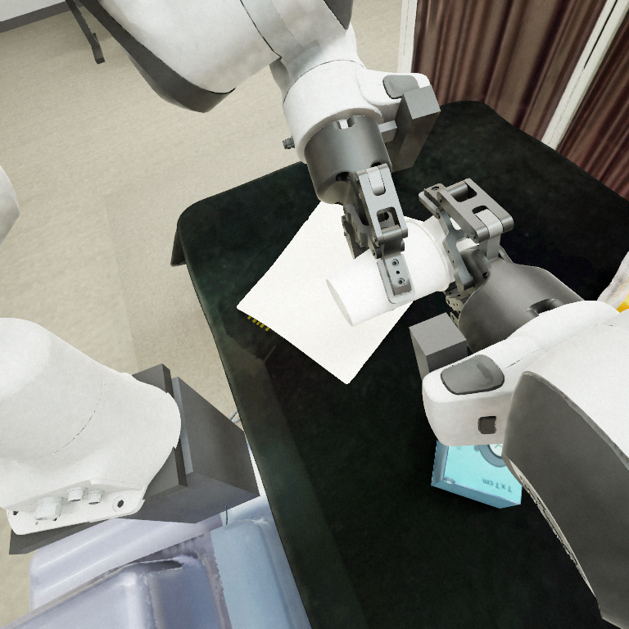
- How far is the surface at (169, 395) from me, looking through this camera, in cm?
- Approx. 48.9 cm
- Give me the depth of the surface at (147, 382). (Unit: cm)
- Approx. 50.2 cm
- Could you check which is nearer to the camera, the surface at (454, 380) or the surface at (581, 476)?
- The surface at (581, 476)
